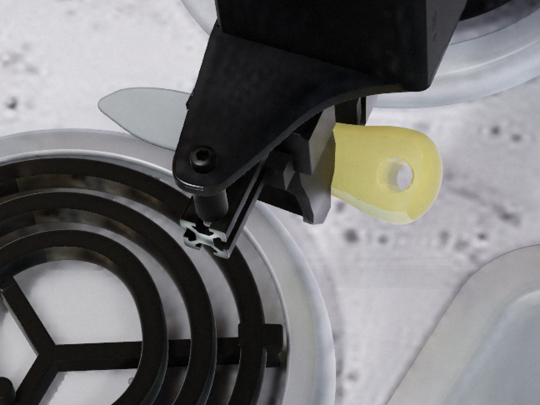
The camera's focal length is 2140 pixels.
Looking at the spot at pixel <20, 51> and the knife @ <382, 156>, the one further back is the spot at pixel <20, 51>.
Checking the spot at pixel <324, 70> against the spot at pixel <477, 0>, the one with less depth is the spot at pixel <324, 70>.
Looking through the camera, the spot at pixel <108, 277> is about 529 millimeters away.
